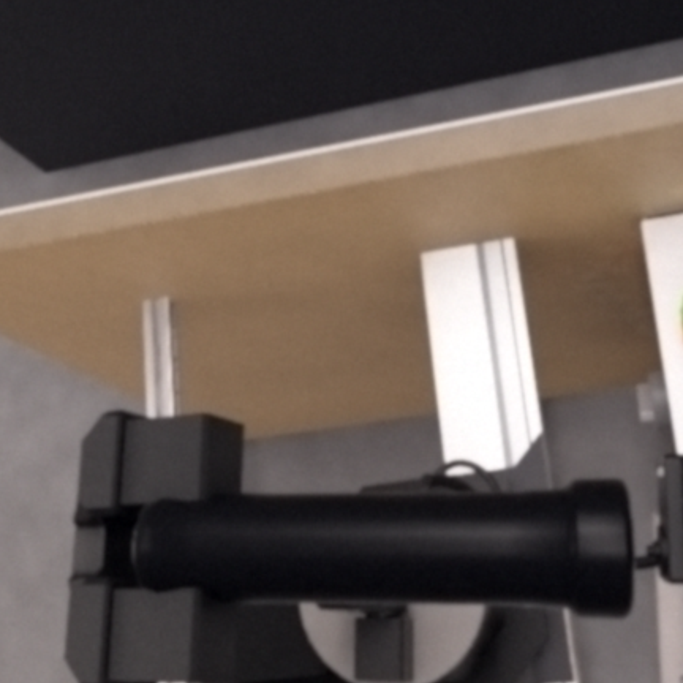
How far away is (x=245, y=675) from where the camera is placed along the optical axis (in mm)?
822

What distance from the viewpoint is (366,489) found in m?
0.858

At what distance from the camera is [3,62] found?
4.413ft

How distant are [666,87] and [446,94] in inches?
31.20

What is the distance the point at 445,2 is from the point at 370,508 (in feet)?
3.072

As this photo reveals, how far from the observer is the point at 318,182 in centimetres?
77.4

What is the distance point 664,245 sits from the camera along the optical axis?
0.858 meters

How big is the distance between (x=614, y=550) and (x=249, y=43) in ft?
3.312

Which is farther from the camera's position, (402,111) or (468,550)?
(402,111)

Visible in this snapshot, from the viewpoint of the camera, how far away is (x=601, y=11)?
1357mm

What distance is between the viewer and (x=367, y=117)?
152.4 cm

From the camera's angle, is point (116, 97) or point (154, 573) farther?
point (116, 97)

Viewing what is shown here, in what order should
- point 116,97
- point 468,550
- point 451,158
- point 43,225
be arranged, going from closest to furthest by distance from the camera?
point 468,550
point 451,158
point 43,225
point 116,97

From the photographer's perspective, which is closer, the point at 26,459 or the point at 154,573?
the point at 154,573

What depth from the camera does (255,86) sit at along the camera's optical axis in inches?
57.04

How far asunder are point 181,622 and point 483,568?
11.5 centimetres

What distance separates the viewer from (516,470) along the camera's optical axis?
84.3 centimetres

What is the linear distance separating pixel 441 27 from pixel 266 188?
2.113 feet

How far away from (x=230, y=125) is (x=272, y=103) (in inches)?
2.93

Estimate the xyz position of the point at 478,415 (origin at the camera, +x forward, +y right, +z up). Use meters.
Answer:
(0.861, 0.092, -0.049)

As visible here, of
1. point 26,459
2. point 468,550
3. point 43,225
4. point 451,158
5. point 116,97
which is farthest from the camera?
point 26,459

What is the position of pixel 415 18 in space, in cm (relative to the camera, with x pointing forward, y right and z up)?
(133.4, 7.8, 34.3)

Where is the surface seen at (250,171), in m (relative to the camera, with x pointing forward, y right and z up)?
(0.789, -0.057, 0.106)
